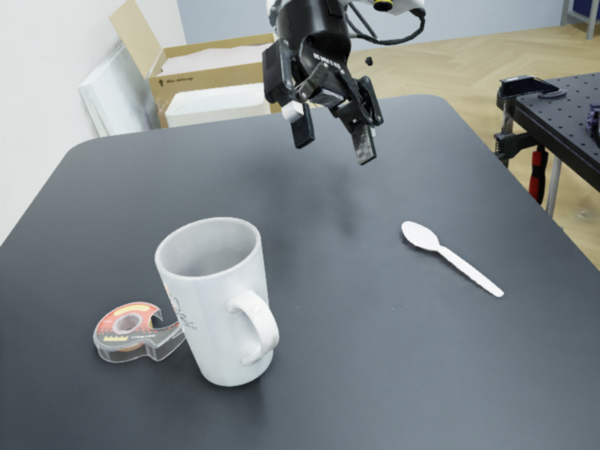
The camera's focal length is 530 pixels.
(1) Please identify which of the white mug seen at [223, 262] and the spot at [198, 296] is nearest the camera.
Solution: The spot at [198, 296]
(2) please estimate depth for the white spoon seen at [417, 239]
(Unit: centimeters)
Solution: 61 centimetres
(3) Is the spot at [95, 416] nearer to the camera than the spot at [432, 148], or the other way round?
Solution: The spot at [95, 416]
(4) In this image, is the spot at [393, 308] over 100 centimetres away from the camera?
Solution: No
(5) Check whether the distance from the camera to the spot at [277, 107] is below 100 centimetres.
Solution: No
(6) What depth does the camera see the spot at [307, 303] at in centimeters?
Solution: 55 centimetres
